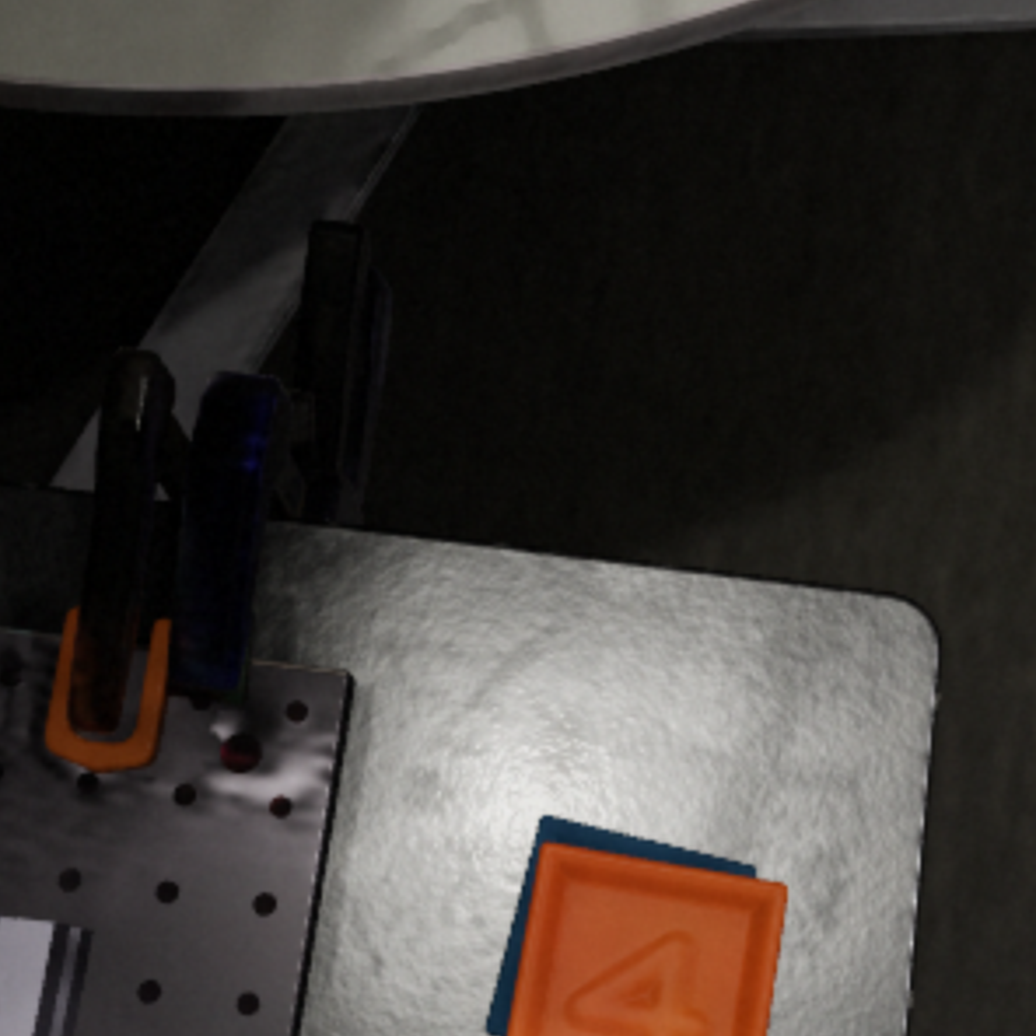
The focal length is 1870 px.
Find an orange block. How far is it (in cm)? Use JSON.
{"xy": [656, 1023], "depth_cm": 39.2}
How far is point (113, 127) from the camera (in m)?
1.378
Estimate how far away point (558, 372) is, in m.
1.336
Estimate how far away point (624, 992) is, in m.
0.393
